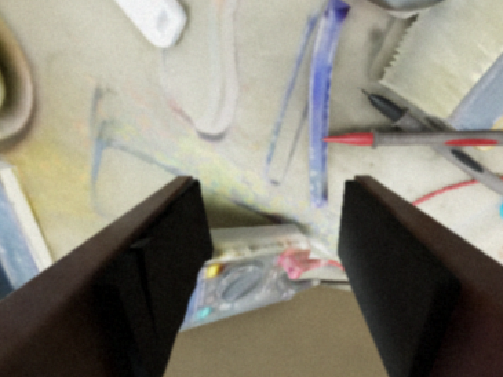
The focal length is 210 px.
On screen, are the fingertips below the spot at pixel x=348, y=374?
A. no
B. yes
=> A
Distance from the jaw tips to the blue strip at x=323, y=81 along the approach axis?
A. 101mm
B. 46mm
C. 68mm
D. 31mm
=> A
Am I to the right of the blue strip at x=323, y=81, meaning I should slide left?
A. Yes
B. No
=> B
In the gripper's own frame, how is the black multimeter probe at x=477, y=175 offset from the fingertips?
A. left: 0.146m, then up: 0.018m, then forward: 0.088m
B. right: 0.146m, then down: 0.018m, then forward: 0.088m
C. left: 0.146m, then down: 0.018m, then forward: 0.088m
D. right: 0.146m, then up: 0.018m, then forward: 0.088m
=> B
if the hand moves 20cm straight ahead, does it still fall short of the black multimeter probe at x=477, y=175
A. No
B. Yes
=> A
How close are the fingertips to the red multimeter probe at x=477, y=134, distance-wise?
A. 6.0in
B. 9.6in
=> A
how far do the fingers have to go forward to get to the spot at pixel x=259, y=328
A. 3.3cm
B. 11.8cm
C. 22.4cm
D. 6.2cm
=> D
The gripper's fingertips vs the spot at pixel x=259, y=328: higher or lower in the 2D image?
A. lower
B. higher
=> B
